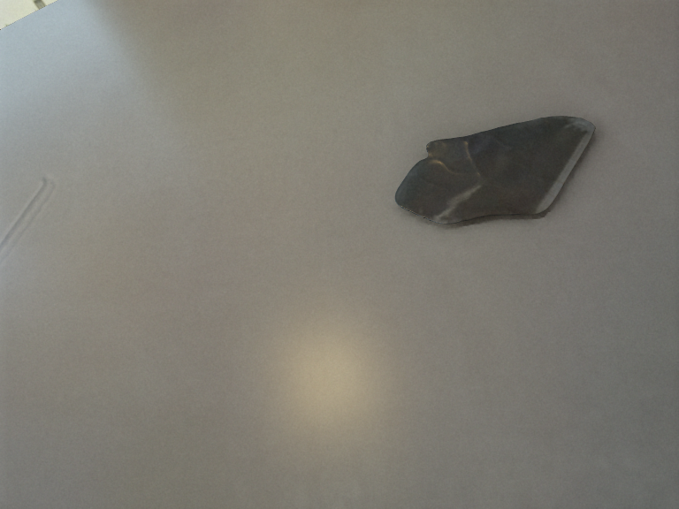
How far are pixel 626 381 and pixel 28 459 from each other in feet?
0.568

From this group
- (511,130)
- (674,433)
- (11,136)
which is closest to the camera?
(674,433)

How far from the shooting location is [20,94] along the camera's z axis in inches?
9.28

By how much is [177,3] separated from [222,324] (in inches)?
9.20

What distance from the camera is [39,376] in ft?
0.446

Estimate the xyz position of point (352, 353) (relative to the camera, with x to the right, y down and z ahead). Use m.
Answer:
(0.004, 0.030, 0.120)

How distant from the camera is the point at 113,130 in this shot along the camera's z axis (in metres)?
0.200

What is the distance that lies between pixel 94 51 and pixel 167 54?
0.186ft

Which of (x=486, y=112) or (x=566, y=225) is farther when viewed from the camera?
(x=486, y=112)

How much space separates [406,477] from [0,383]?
139mm

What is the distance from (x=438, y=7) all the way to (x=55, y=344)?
22.8 cm

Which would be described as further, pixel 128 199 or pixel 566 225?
pixel 128 199

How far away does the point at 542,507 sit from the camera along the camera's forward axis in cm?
9.3

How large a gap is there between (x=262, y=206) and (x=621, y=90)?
0.480 ft

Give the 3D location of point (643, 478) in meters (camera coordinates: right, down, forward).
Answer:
(0.071, 0.052, 0.093)

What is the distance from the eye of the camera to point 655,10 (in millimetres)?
173

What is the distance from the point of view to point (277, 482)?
0.106 m

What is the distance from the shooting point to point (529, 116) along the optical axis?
0.155 metres

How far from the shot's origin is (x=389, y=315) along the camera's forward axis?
124mm

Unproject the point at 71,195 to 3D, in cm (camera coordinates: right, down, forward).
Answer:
(-12.2, -2.7, 18.1)

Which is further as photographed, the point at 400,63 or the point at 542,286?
the point at 400,63

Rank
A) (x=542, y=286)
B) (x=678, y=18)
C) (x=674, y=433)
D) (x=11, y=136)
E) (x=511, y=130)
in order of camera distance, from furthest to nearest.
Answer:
1. (x=11, y=136)
2. (x=678, y=18)
3. (x=511, y=130)
4. (x=542, y=286)
5. (x=674, y=433)

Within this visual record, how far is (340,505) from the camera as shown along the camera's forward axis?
0.101 m
